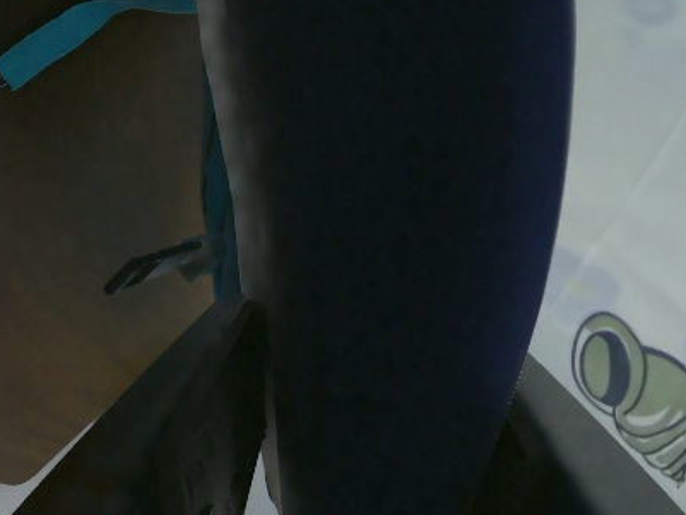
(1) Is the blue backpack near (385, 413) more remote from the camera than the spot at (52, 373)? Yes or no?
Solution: No
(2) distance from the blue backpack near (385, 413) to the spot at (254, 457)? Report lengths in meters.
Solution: About 0.039 meters
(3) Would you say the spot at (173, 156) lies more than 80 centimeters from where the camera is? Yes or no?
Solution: No
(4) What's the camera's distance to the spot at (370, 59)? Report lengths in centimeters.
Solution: About 3.3 centimeters
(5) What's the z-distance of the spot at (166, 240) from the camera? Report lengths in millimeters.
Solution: About 417 millimeters
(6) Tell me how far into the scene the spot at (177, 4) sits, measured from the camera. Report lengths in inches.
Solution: About 9.3 inches
